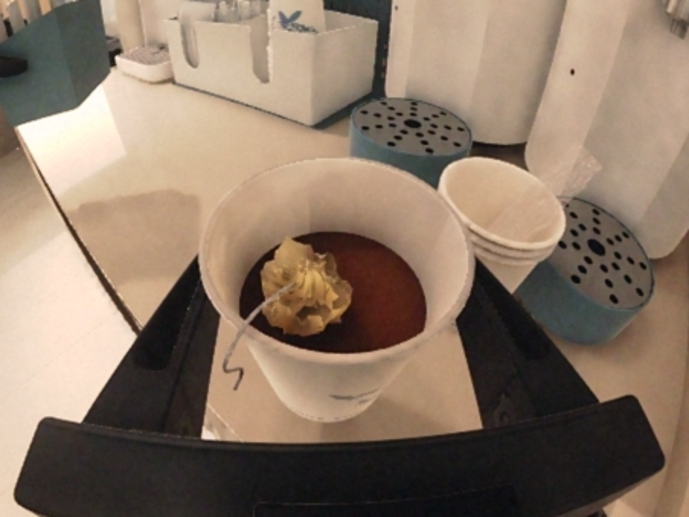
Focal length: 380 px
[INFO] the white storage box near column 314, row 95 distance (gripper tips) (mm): 306
